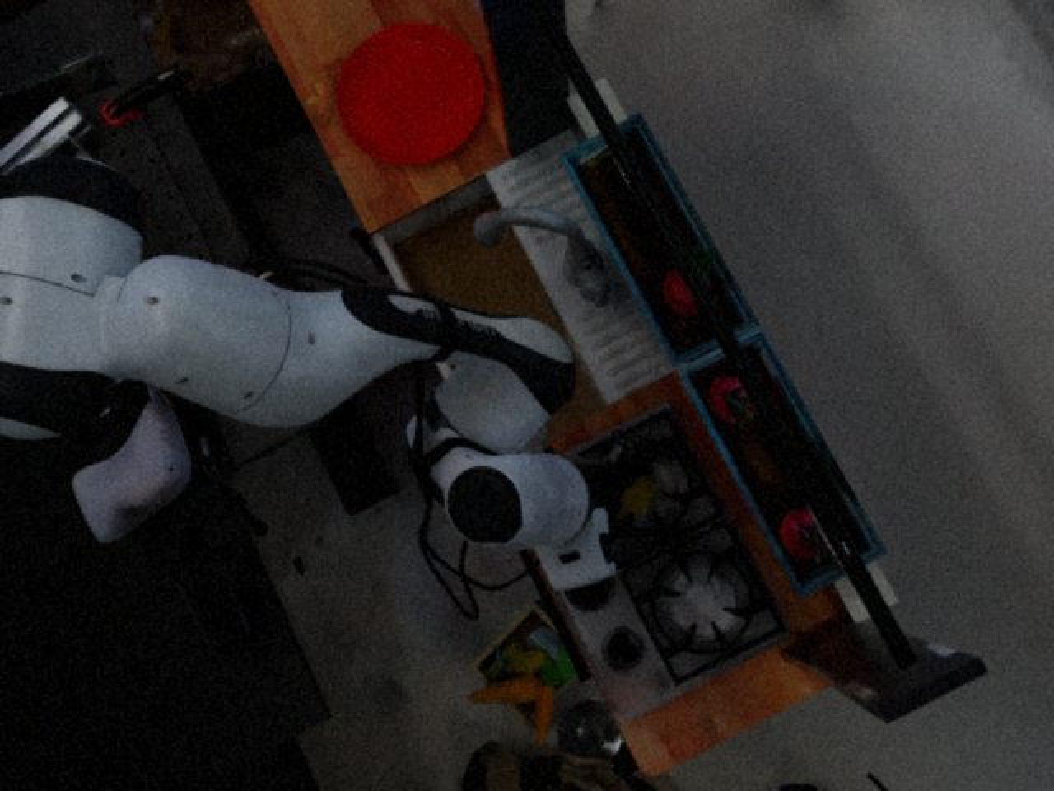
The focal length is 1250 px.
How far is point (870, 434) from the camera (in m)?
1.999
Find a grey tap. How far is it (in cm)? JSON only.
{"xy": [494, 231], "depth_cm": 133.8}
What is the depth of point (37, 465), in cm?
138.2
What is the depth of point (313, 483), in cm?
206.6
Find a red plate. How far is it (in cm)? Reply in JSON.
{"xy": [405, 78], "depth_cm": 154.6}
